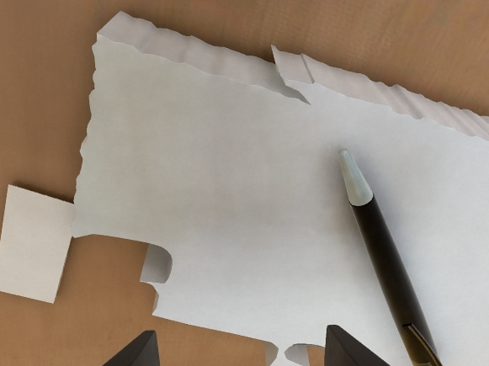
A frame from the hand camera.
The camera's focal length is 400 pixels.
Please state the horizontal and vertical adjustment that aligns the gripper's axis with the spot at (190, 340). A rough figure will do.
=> Left 3 cm, down 8 cm
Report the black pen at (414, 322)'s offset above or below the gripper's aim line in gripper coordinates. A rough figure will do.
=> Down 3 cm
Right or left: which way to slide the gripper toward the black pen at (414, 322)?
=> Right
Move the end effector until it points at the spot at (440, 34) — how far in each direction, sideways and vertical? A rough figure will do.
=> Right 7 cm, up 8 cm
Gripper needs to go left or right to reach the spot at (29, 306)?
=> Left
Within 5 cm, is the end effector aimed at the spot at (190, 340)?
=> No
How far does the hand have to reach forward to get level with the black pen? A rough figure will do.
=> 4 cm
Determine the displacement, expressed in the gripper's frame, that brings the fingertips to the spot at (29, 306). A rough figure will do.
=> Left 11 cm, down 5 cm, forward 9 cm
